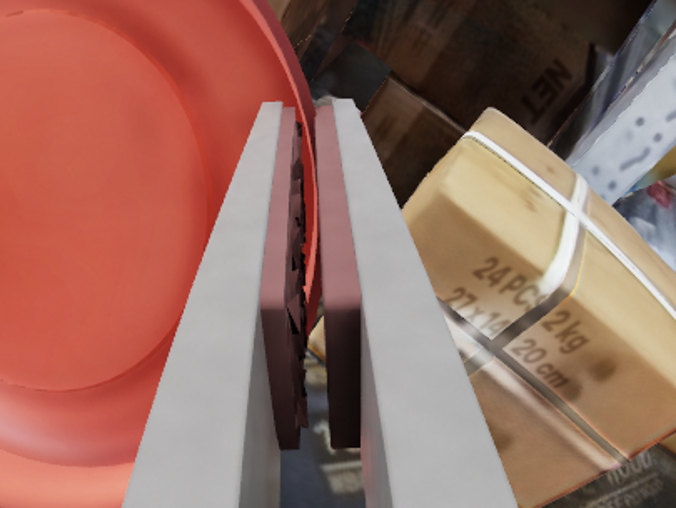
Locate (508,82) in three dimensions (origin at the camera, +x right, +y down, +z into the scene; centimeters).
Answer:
(16.5, -16.5, 51.2)

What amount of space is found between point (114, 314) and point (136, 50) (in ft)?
0.173

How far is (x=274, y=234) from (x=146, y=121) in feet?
0.202

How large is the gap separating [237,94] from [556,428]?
1.208ft

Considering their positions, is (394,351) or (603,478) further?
(603,478)

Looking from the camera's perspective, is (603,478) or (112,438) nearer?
(112,438)

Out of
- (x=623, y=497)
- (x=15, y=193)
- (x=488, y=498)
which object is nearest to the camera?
(x=488, y=498)

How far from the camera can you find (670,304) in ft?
1.235

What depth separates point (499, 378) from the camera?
1.243 feet

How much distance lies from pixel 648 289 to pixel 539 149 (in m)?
0.136

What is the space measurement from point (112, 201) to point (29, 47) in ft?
0.122

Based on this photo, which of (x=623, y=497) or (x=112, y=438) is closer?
(x=112, y=438)

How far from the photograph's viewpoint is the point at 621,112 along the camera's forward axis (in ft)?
1.343

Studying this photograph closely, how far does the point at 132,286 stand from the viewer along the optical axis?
107 mm

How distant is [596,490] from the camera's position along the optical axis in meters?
0.508

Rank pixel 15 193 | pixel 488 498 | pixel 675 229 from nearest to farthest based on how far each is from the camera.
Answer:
pixel 488 498
pixel 15 193
pixel 675 229

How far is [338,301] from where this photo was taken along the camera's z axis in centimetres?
4.5

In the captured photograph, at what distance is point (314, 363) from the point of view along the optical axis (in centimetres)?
46.0

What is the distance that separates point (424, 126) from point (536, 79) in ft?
0.410

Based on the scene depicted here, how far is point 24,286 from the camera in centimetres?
10.6

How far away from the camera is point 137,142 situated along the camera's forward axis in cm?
10.2

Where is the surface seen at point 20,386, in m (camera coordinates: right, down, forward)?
(-0.072, 0.031, 0.111)

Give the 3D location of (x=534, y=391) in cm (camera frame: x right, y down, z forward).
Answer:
(13.8, 9.8, 37.2)
